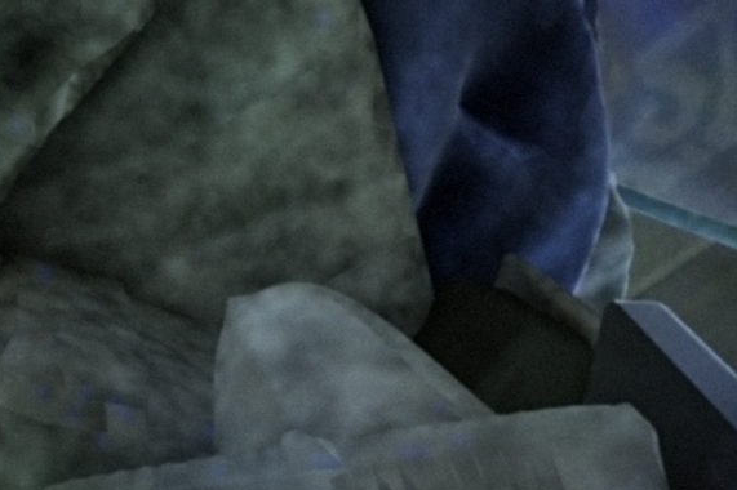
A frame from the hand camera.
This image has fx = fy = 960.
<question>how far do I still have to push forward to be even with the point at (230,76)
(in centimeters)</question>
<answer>5.9</answer>
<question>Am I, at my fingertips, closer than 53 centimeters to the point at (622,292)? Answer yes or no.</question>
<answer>Yes</answer>
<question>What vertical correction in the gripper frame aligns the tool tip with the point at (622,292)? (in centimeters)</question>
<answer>down 6.3</answer>
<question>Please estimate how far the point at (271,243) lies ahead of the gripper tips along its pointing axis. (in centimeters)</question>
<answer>6.2</answer>
